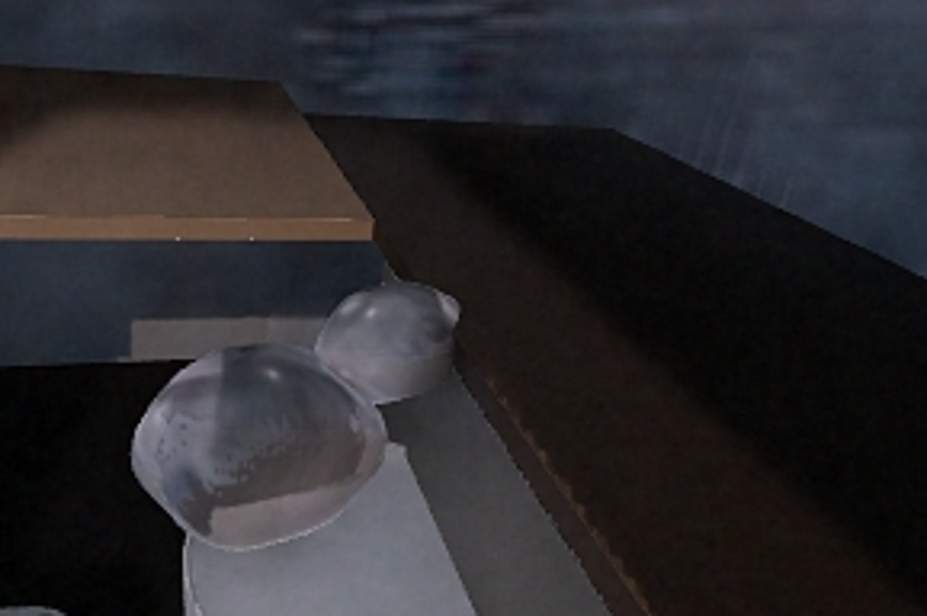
object length the translucent grey bag at 299,421: 0.184 metres
the translucent grey bag at 299,421 width across: 0.098 metres
the translucent grey bag at 299,421 distance from viewpoint: 0.384 metres
